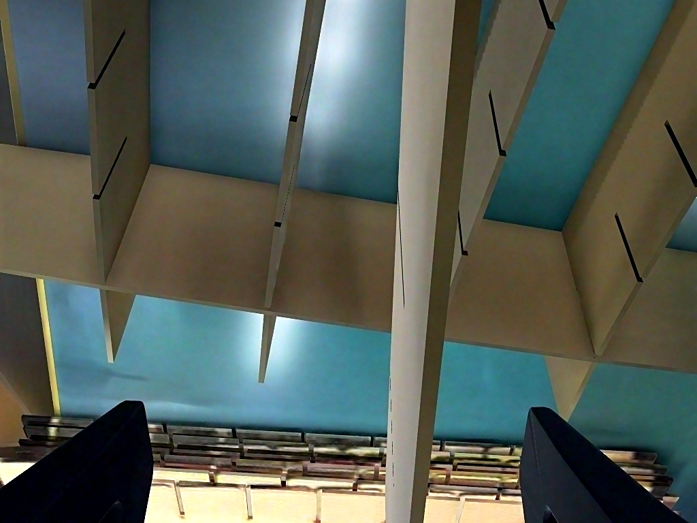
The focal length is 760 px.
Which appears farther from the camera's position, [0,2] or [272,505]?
[272,505]

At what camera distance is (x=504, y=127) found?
31.1 centimetres

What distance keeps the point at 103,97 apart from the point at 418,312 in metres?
0.22

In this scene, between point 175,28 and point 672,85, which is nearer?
point 672,85

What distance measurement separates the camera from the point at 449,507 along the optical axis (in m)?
0.60

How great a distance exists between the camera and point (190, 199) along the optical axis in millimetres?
428

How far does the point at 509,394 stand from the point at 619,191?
0.23 m

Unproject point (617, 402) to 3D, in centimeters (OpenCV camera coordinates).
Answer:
(20.5, 10.7, 57.6)

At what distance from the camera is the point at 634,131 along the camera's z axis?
38.6cm

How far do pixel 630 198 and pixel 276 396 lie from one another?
32.0cm

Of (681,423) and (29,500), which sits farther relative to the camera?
(681,423)

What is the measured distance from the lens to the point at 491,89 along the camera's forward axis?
34.4 centimetres

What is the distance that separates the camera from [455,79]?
0.303ft

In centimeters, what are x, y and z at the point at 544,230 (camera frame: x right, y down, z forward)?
(12.0, -1.9, 46.3)

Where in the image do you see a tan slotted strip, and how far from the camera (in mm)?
(463, 457), 606 mm

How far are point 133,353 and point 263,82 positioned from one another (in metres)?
0.26

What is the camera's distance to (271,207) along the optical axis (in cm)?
43.5

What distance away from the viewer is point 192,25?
0.38 metres
